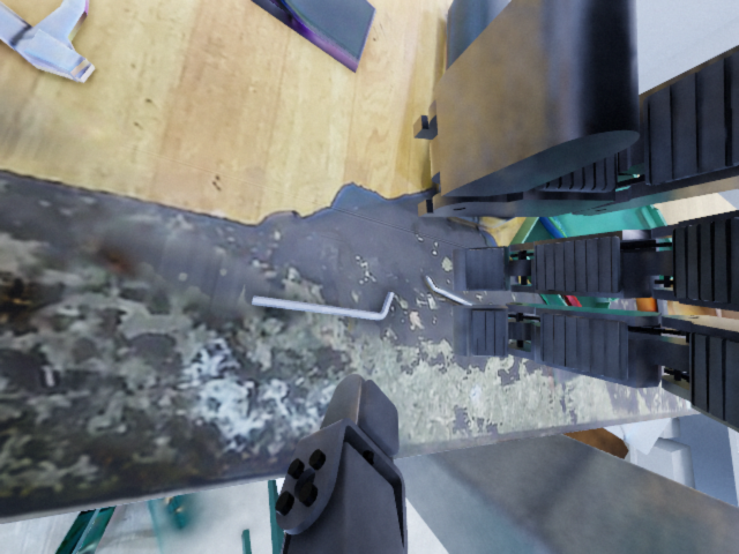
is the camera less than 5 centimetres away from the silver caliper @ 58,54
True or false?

false

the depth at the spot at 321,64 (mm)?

That's 184 millimetres.

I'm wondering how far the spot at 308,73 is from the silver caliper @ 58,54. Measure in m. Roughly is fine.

Best guess: 0.13 metres.

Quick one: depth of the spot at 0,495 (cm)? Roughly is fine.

Depth: 10 centimetres.

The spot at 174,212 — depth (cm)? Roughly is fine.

About 14 centimetres.

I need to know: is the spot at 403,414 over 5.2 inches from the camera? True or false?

true

